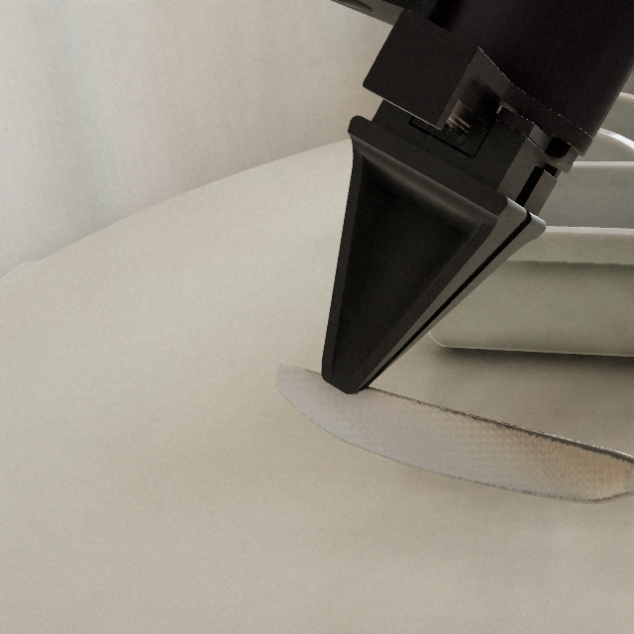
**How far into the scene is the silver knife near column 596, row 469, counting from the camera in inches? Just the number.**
14.5

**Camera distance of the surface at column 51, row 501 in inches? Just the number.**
18.8

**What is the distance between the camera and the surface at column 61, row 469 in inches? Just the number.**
19.7

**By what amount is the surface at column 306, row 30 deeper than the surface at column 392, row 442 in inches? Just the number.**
22.4

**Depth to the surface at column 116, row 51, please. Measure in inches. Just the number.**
34.2

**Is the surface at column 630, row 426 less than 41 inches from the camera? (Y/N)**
Y

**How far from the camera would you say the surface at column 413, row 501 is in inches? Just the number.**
17.3

